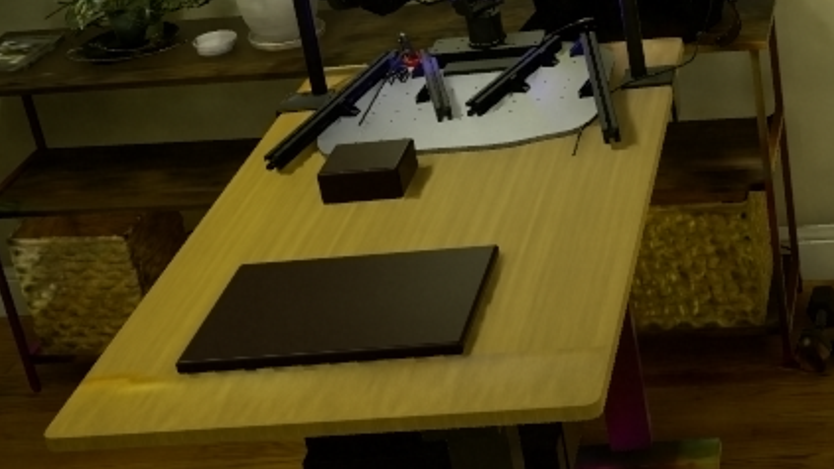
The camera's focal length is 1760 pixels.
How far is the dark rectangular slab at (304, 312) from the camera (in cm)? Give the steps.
Actual span ≈ 37.4 cm
Opposite edges: (203, 320), (482, 299)
Span in pixels = √((482 − 203)² + (320 − 299)²) = 280 px
Distance from the camera = focal length × actual span / span in pixels = 1760 × 37.4 / 280 = 235.1 cm
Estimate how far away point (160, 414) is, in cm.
213.4
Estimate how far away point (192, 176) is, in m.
3.944
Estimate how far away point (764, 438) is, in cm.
355.5
